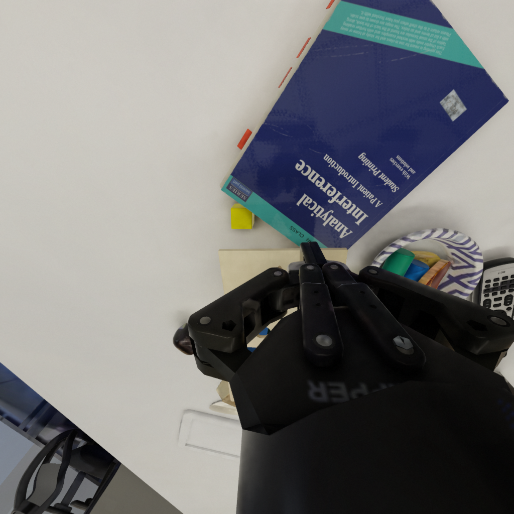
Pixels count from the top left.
gripper has to go left to reach the book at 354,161? Answer yes or no. no
Sideways adjustment for the surface at 264,167 (inches)? 1.3 left
Could you say whether the surface at 330,212 or the surface at 56,118 is closer to the end effector tips? surface at 330,212
How far forward along the gripper's pointing direction does the book sit relative to the gripper's fingertips (inches)? Digits only. 4.7
What forward distance along the approach axis separates the fingertips from the surface at 264,167 (inches)? Digits only. 4.8
how far is the book off the gripper line vertically in the hand cam
(in inches) 2.2 up
